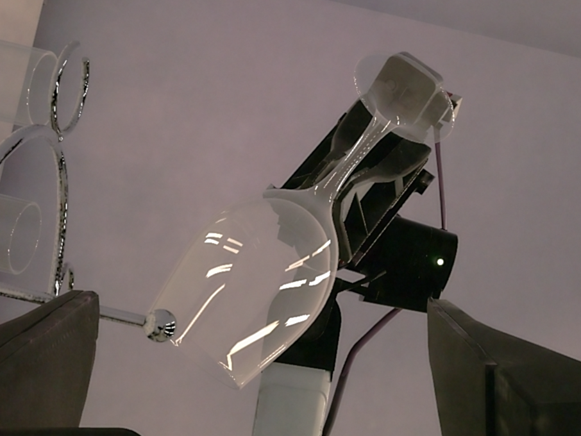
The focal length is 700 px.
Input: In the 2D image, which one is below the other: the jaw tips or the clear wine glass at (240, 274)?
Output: The jaw tips
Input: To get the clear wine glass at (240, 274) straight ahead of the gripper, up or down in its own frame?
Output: Down
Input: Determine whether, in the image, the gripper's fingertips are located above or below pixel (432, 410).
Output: Above
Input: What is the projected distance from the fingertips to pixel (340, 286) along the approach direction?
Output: 13.7in
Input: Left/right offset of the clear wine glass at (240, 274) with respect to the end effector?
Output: Left by 0.8in
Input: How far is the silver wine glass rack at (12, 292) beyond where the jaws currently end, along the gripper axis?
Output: 4.7in
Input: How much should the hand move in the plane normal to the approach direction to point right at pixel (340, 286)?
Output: Right by 1.6in and down by 2.9in
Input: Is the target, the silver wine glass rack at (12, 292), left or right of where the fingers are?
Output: Left
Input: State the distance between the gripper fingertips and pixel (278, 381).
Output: 14.2in
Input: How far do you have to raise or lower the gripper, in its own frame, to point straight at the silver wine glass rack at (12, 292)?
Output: Down by 0.7in
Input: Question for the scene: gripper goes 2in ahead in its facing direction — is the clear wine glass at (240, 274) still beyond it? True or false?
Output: True
